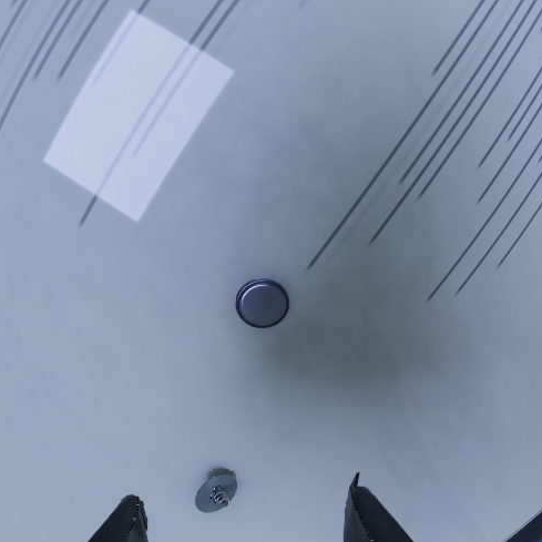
Check whether the thin grey disc at <211, 501> sits less than 30 cm away from the jaw tips. (yes/no)
yes
Check whether the silver button battery at <255, 300> sits less than 5 cm away from the jaw tips. (yes/no)
no
